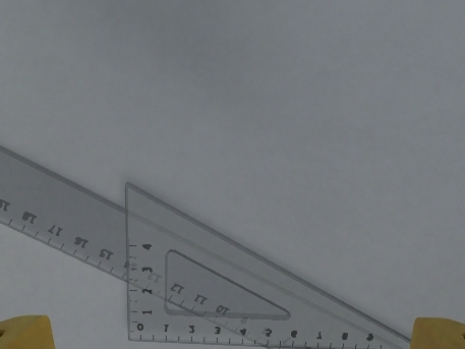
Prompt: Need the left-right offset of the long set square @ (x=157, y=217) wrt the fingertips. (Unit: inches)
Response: left: 1.0 in

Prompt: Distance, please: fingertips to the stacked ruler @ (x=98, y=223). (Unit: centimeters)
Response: about 7.3 cm

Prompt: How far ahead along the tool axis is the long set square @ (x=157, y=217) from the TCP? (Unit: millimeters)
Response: about 55 mm

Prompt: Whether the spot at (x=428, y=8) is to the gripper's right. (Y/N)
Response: Y

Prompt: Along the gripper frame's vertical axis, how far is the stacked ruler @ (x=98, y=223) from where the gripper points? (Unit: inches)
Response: down: 0.4 in

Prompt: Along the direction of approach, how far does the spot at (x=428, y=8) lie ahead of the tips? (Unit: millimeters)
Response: about 60 mm

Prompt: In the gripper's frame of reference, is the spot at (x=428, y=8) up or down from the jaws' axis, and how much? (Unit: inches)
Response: up: 2.5 in

